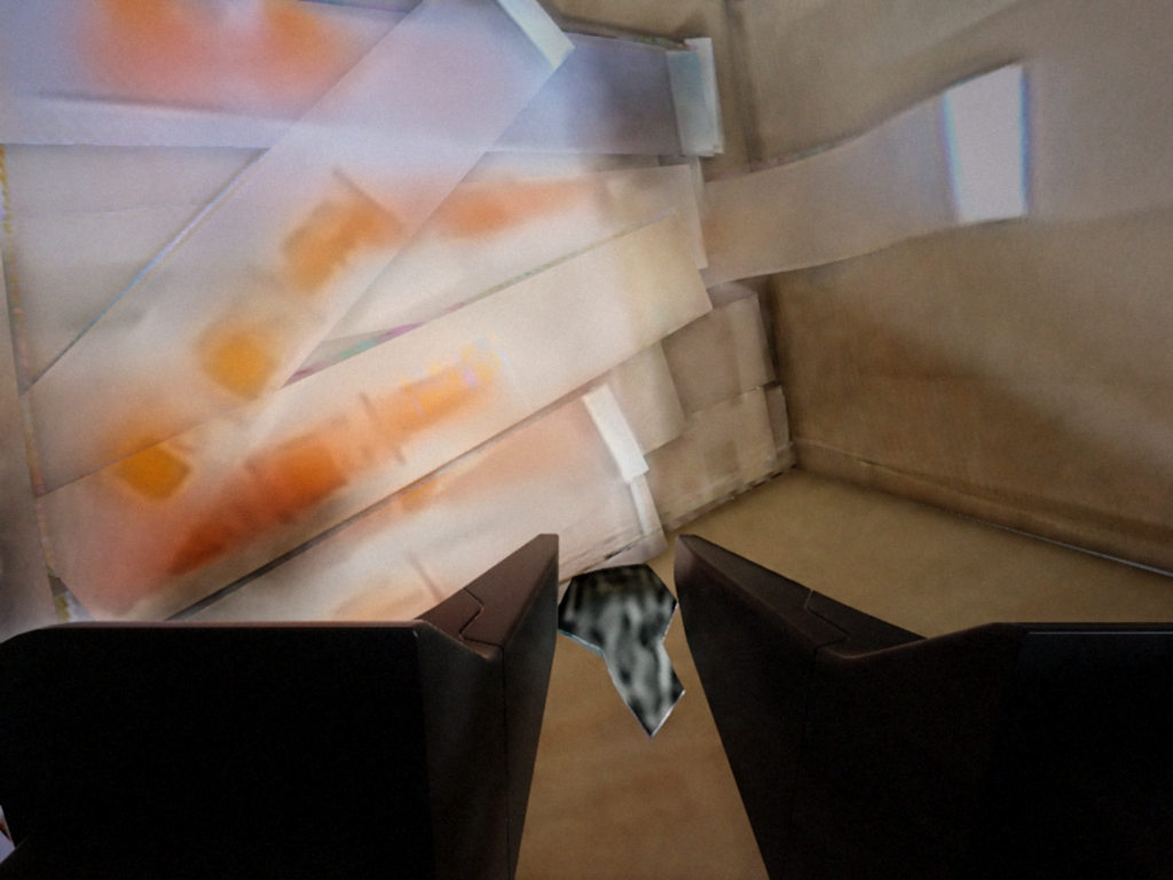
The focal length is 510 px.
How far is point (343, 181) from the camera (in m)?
0.166
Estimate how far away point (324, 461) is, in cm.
16.6
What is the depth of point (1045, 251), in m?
0.163
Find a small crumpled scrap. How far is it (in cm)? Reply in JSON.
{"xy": [634, 653], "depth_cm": 10.0}
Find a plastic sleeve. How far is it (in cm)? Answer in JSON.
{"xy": [132, 362], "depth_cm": 14.6}
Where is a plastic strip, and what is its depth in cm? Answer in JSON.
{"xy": [162, 556], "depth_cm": 14.9}
